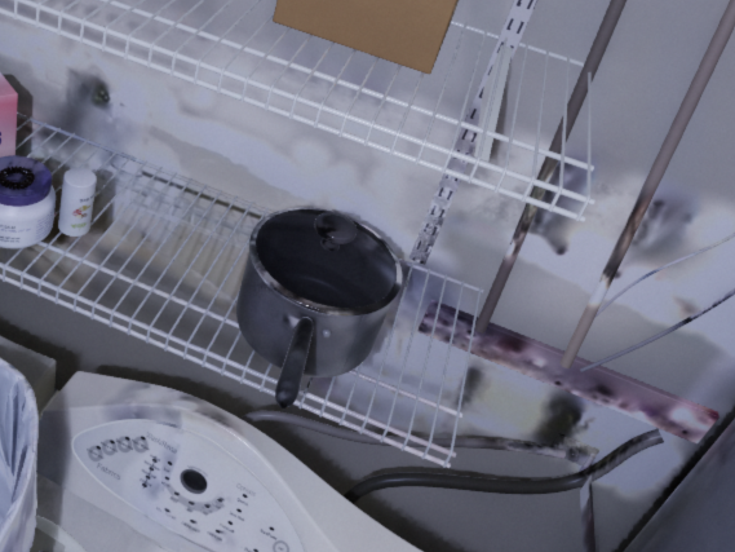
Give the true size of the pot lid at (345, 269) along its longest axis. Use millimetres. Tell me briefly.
The length of the pot lid at (345, 269) is about 187 mm.
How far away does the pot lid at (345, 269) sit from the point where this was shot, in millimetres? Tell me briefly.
From where the picture was taken, the pot lid at (345, 269) is about 978 mm away.
